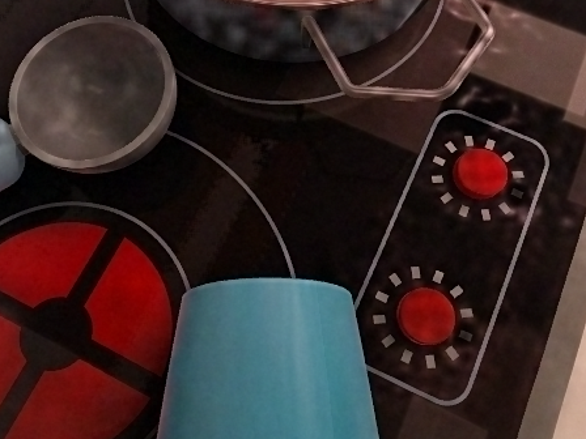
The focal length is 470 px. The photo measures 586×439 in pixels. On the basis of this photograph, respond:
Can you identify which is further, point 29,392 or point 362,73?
point 362,73

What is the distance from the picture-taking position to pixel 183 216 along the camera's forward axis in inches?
4.36

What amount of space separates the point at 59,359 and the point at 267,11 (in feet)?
0.287

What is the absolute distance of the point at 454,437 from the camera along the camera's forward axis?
3.93 inches

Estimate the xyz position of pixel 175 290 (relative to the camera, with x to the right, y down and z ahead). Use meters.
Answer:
(-0.026, 0.016, 0.106)

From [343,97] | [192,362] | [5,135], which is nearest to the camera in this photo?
[192,362]

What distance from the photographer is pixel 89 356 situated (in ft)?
0.334

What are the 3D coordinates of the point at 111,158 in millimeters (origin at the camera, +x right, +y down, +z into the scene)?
(-37, -13, 95)

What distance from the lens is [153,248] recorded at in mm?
108

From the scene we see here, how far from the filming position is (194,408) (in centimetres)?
6.9

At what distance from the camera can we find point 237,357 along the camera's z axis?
0.070m

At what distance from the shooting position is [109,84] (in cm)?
11.5

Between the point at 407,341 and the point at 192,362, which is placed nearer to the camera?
the point at 192,362

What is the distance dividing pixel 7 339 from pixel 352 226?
0.264ft

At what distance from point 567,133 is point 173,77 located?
96 mm

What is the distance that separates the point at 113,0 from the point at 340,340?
0.110 metres

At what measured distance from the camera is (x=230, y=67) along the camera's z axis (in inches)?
4.79

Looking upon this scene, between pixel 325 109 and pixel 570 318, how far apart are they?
7.3 centimetres

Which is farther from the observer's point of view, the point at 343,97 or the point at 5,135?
the point at 343,97

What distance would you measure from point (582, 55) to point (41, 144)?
5.35 inches

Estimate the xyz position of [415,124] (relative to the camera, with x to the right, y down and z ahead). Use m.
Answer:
(0.030, -0.024, 0.119)

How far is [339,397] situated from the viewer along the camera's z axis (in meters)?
0.071

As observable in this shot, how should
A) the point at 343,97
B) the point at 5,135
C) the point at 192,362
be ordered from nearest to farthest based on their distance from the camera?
the point at 192,362, the point at 5,135, the point at 343,97
